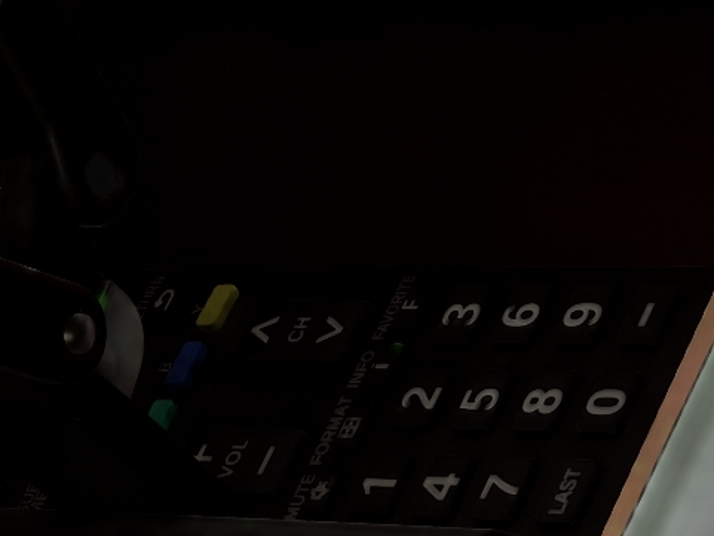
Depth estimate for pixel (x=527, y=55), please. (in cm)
63.4
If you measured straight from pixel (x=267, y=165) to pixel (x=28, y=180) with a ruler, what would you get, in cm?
17.7
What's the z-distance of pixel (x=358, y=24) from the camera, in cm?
66.1
